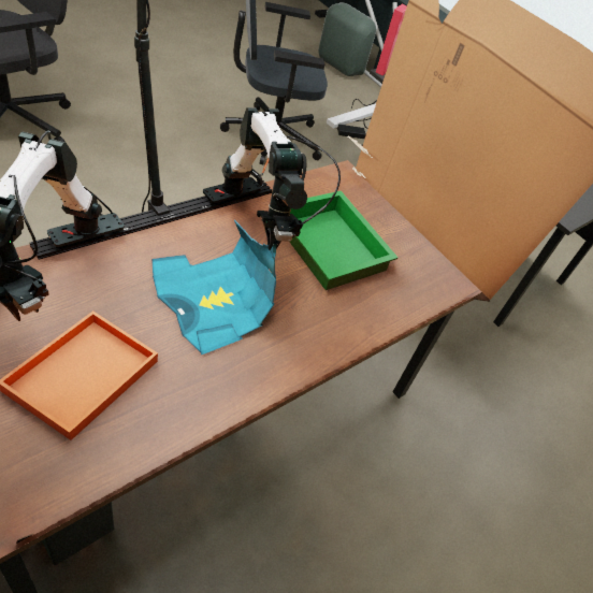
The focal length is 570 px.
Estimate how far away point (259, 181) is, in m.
2.071
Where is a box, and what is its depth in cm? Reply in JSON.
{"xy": [89, 371], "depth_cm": 144.0}
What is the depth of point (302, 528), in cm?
206.2
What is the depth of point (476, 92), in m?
1.839
